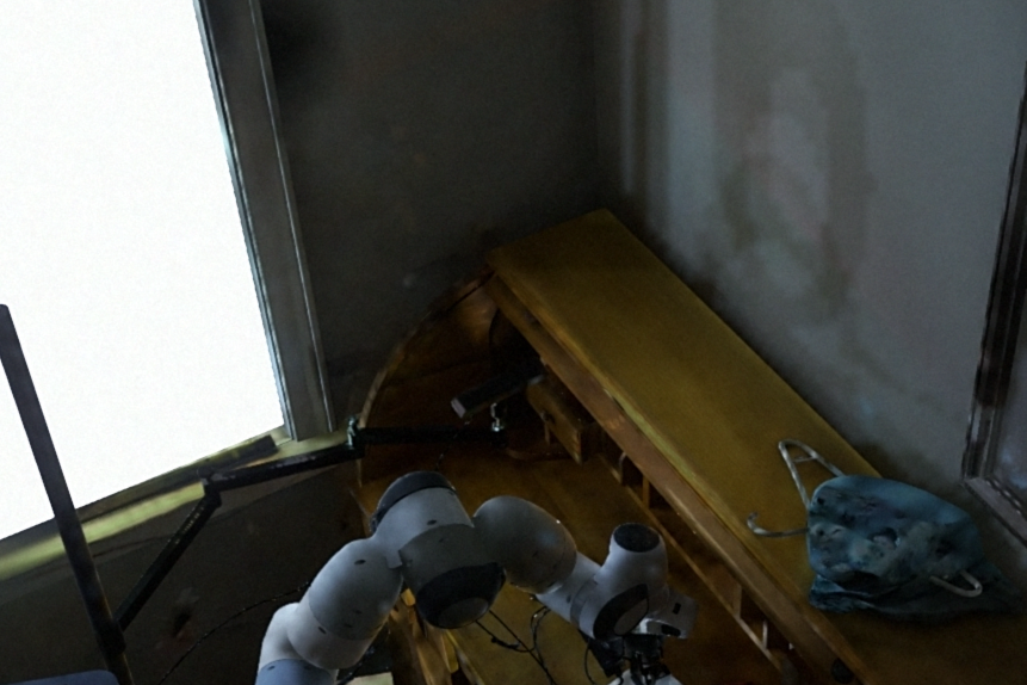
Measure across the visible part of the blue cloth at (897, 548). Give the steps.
Real span ≈ 25.9 cm
Edge pixels: (806, 538), (989, 560)
Span in pixels = sqrt((989 - 806)^2 + (560 - 538)^2) = 184 px
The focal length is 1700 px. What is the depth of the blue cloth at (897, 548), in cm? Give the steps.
Distance from the camera = focal length * real span / span in pixels = 1700 * 25.9 / 184 = 239.3 cm
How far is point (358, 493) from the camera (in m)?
3.21
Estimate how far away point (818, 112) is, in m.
2.40
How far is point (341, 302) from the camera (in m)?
3.07
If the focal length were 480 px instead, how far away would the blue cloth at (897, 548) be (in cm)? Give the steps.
Distance from the camera = focal length * real span / span in pixels = 480 * 25.9 / 184 = 67.6 cm
